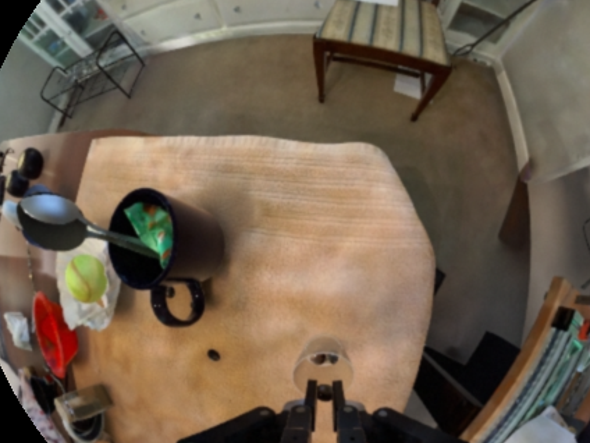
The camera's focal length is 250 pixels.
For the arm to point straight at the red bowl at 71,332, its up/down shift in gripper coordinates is 4.9 centimeters down.
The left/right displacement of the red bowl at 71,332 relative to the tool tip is 40.7 centimeters left.
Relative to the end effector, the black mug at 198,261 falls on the left.
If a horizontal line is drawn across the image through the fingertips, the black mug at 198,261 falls above it.
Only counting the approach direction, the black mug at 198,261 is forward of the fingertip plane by 2.9 centimeters.
